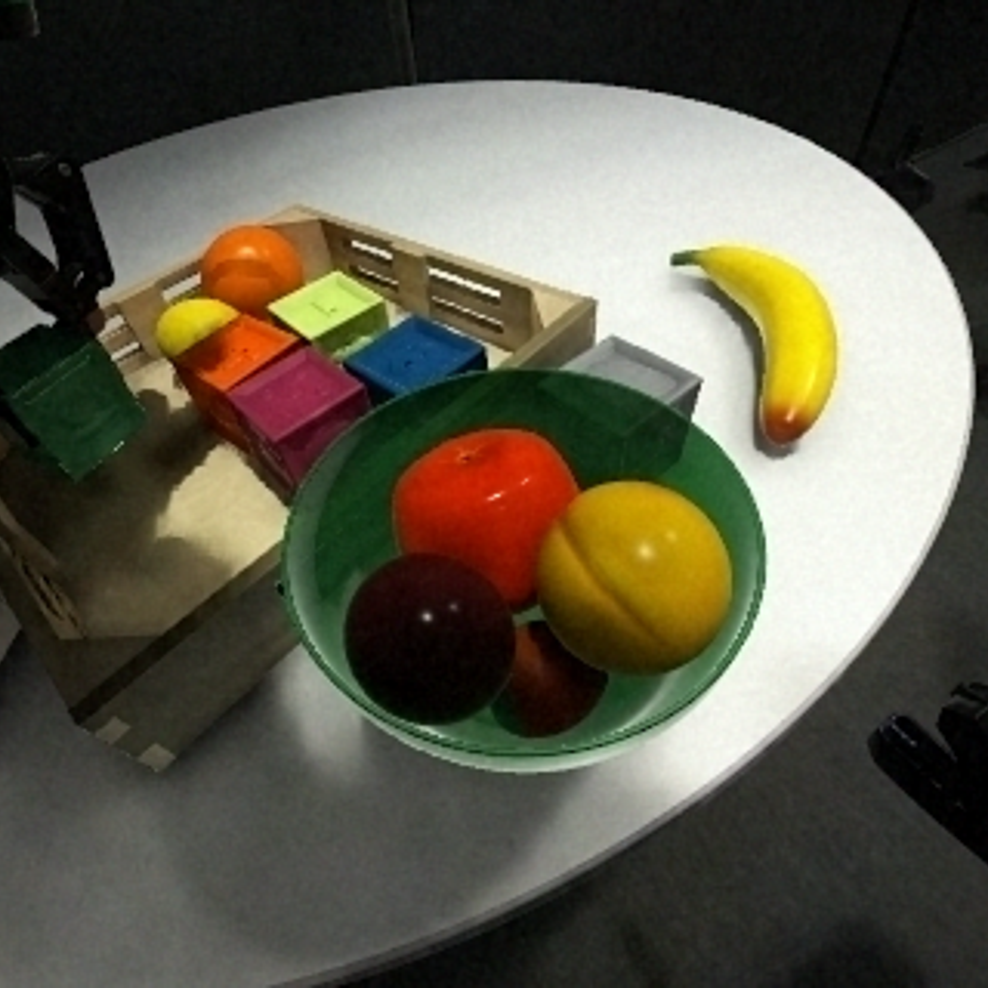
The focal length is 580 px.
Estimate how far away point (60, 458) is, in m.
0.292
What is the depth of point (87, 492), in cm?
34.6
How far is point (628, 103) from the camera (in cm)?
66.2
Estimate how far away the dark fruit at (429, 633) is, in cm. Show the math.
Physical size ~ 4.9 cm
Edge pixels: (429, 553), (429, 725)
Size in pixels = 725 - 553 = 172 px
Depth = focal length * physical size / size in pixels = 580 * 4.9 / 172 = 16.5 cm
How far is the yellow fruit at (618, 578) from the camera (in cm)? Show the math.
Physical size ~ 5.5 cm
Edge pixels: (534, 578), (730, 578)
Size in pixels = 730 - 534 = 196 px
Depth = focal length * physical size / size in pixels = 580 * 5.5 / 196 = 16.3 cm
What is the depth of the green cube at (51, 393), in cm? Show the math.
Physical size ~ 7.8 cm
Edge pixels: (15, 339), (98, 464)
Size in pixels = sqrt((98 - 15)**2 + (464 - 339)**2) = 150 px
Depth = focal length * physical size / size in pixels = 580 * 7.8 / 150 = 30.2 cm
